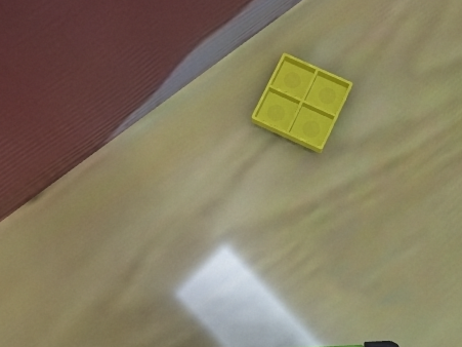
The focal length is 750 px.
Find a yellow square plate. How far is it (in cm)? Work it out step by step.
Location: (289, 92)
Edges: (285, 137), (317, 66)
Size in the image = √((317 − 285)² + (137 − 66)²) = 78 px
True size ≈ 3.3 cm
Depth = focal length × true size / size in the image = 750 × 3.3 / 78 = 31.7 cm
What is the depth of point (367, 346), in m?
0.17
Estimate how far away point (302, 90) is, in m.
0.31
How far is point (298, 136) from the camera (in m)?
0.31
